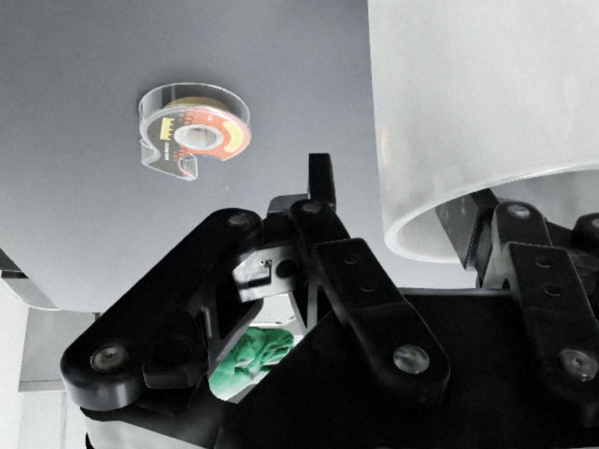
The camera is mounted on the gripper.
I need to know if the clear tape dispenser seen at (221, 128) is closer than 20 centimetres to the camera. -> No
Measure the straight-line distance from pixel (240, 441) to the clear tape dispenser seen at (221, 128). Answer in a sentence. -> The actual distance between pixel (240, 441) and the clear tape dispenser seen at (221, 128) is close to 24.6 centimetres.
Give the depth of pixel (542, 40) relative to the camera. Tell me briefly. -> The range from the camera to pixel (542, 40) is 12.9 centimetres.
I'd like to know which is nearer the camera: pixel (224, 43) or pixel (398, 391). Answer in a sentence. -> Comparing pixel (224, 43) with pixel (398, 391), the nearer to the camera is pixel (398, 391).
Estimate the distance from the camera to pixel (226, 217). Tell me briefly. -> The distance between the lens and pixel (226, 217) is 11.8 centimetres.
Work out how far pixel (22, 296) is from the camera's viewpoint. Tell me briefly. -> Pixel (22, 296) appears at a camera distance of 179.4 centimetres.
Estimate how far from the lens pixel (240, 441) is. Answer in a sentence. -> As far as I can tell, pixel (240, 441) is 6.9 centimetres from the camera.
